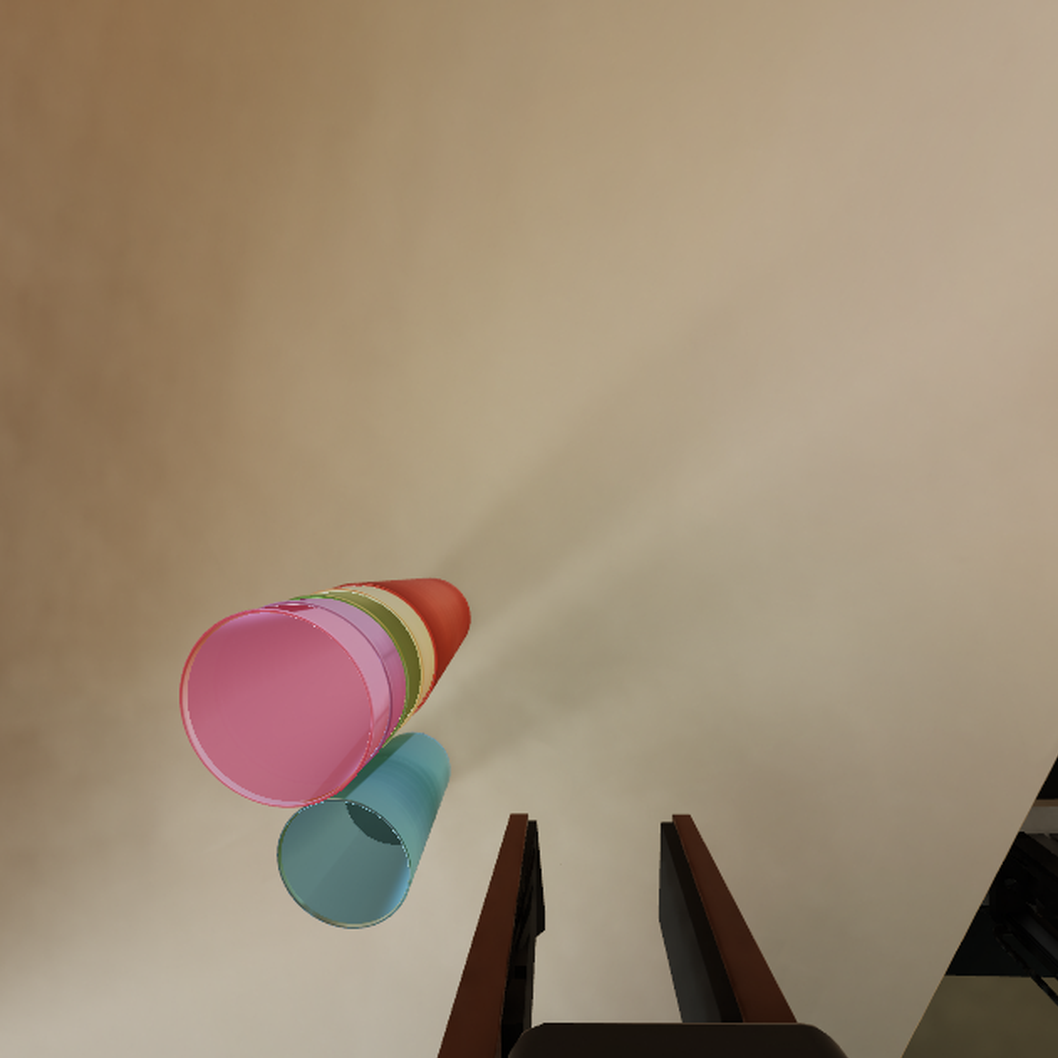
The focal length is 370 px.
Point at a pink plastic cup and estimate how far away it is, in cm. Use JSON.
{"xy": [282, 696], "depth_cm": 17.4}
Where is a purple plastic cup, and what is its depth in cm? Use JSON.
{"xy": [378, 639], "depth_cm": 14.8}
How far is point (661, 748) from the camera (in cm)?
26.7
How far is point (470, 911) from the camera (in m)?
0.292
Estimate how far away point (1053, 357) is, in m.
0.223
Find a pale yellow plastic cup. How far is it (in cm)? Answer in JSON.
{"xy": [418, 631], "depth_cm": 17.5}
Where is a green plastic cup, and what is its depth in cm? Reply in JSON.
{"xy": [379, 617], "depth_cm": 15.7}
